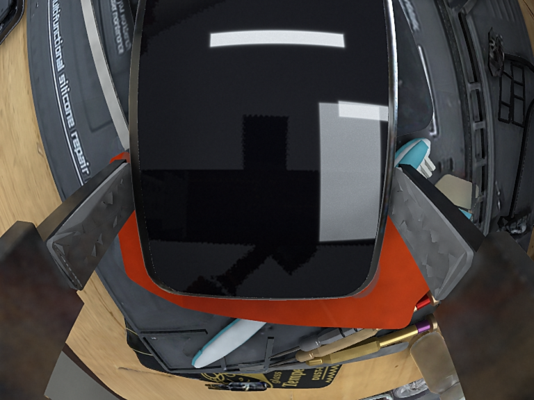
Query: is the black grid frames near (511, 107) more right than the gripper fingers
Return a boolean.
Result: true
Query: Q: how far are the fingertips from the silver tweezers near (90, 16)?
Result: From the end effector fingertips to the silver tweezers near (90, 16) it is 11.6 cm.
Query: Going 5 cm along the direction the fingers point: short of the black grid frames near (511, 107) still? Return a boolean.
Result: false
